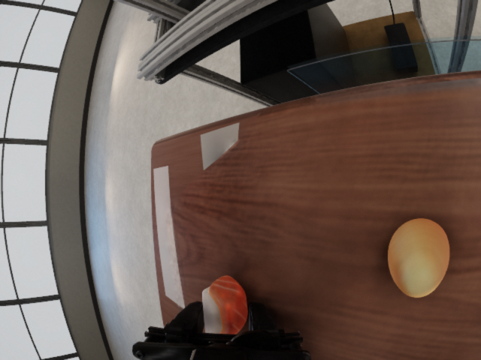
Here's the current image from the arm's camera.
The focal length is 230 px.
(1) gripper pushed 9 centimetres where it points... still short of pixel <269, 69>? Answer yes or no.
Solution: Yes
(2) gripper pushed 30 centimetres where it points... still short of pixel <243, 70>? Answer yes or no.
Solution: No
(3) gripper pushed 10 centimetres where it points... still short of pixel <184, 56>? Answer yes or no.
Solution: No
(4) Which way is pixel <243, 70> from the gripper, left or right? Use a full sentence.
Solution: With respect to the fingers, pixel <243, 70> is located on the right.
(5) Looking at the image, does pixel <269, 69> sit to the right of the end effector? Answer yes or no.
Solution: Yes
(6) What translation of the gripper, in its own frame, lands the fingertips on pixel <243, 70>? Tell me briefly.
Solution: Move 1.6 centimetres right, 35.0 centimetres up and 21.2 centimetres forward.
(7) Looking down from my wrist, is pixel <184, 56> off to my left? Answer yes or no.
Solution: Yes
